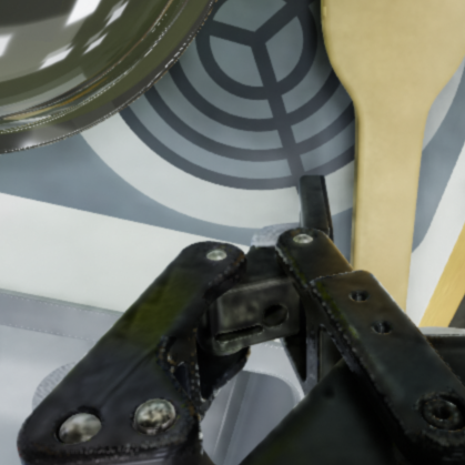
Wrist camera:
The forward offset of the surface at (132, 221) from the gripper's fingertips along the gripper's axis is 1 centimeter.
In the eye-in-hand camera, the up/down gap between the gripper's aim and the surface at (262, 121) is 2 centimeters up.
For alignment with the surface at (70, 289), the direction of travel is left.
For the fingers to point right at the surface at (70, 289), the wrist-cam view says move down.
Pointing the TCP at the surface at (132, 221) means moving it in the image down.
For the fingertips to be even with the surface at (70, 289), the arm must advance 1 centimeter.
The depth at the surface at (262, 121) is 17 centimeters.
